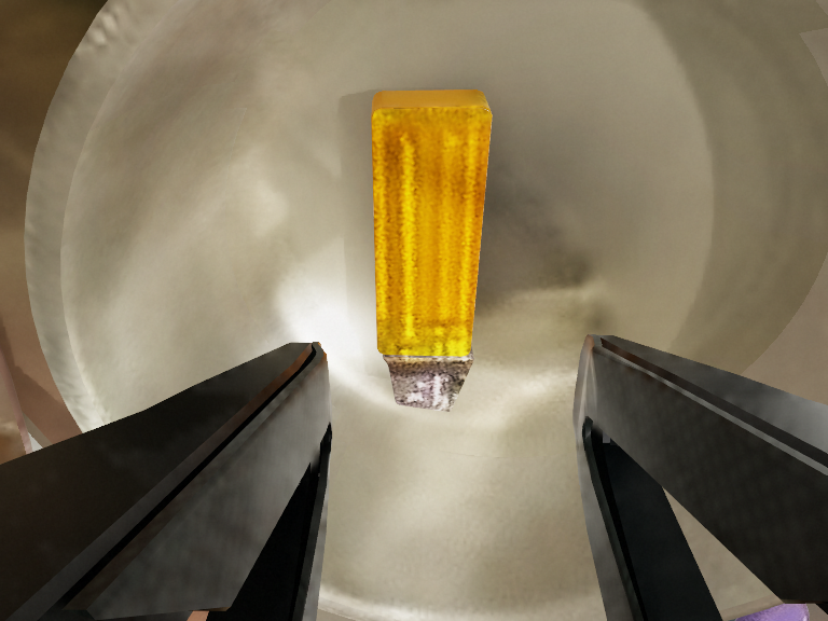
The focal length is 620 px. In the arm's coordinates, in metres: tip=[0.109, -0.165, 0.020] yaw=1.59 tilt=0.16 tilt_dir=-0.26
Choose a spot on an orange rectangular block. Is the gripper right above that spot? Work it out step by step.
Orange rectangular block: pixel (440, 259)
Where the gripper would land: (454, 199)
Offset right in the picture ~ -0.002 m
Offset up in the picture ~ -0.014 m
Picture right, in the arm's axes = (cos(yaw), sin(yaw)) = (cos(1.59), sin(1.59)) = (-0.019, 1.000)
Picture up, in the arm's axes = (-sin(yaw), cos(yaw)) = (-1.000, -0.019)
Move = offset right * picture right + offset up * picture up = -0.002 * (-0.019, 1.000) + (-0.014) * (-1.000, -0.019) = (0.014, -0.002) m
Goal = tip + move = (0.109, -0.165) + (0.014, -0.002) = (0.123, -0.167) m
Distance to move = sqrt(0.014**2 + (-0.002)**2) = 0.014 m
Lined up (within 0.02 m)? 0.014 < 0.02, so yes
